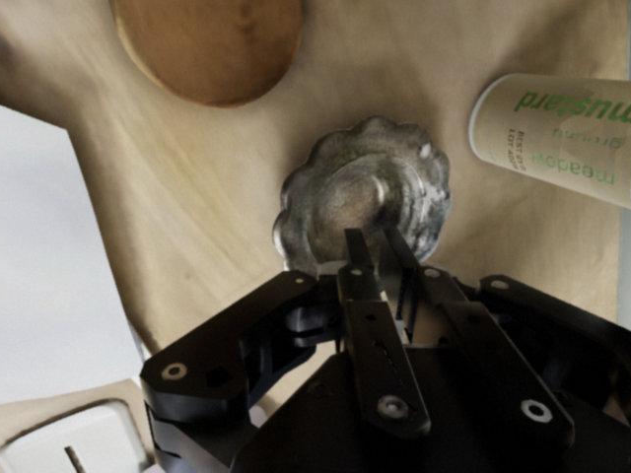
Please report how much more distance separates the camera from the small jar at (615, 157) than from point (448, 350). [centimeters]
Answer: 5.1
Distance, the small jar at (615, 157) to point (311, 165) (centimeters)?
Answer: 11.1
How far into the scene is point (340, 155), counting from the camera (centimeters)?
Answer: 16.4
